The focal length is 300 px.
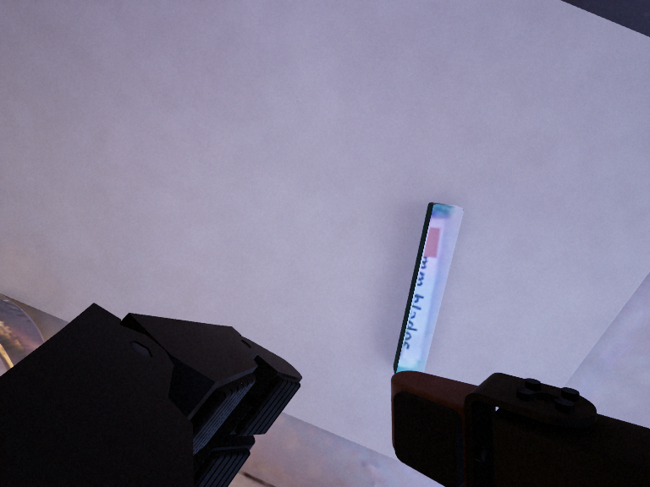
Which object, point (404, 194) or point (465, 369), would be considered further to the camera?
point (465, 369)

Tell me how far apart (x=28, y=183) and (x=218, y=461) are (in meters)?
0.232

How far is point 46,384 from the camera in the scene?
2.8 cm

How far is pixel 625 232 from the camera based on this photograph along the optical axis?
177 millimetres

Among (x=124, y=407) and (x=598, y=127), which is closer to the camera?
(x=124, y=407)

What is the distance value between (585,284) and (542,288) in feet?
0.080

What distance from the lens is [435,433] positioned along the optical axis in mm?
89

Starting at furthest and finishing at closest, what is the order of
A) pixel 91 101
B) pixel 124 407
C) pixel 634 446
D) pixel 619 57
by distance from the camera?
pixel 91 101 → pixel 619 57 → pixel 634 446 → pixel 124 407

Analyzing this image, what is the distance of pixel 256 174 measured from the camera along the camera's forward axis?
191 millimetres

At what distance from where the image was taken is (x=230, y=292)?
8.36 inches

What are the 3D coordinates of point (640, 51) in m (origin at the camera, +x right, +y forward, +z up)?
(0.160, 0.155, 0.098)

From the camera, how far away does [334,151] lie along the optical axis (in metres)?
0.183

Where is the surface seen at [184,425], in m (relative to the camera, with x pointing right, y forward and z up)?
(-0.017, 0.038, -0.023)

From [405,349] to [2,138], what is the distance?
11.77 inches

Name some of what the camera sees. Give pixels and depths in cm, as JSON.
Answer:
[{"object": "long narrow box", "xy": [443, 241], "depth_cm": 17.5}]

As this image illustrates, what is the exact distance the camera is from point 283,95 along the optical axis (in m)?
0.178

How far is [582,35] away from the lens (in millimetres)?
156

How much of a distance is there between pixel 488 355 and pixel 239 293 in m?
0.174
